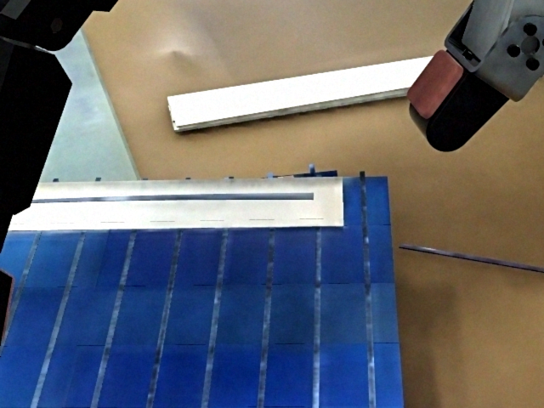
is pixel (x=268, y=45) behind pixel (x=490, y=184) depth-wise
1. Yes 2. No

1

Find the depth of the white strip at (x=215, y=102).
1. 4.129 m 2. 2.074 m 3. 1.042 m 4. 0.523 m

4

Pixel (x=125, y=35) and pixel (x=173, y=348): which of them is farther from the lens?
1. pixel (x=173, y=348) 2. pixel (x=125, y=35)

2

